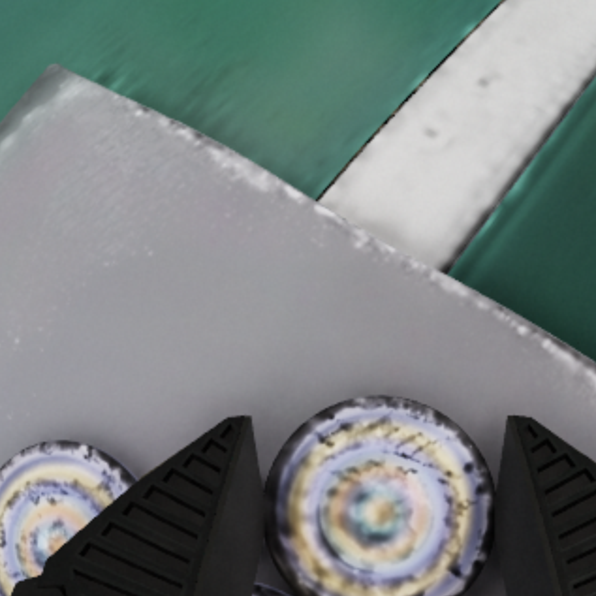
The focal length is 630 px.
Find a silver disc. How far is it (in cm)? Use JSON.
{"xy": [365, 484], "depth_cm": 12.2}
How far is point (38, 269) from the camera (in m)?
0.138
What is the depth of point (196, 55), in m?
0.166
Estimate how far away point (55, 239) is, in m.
0.139
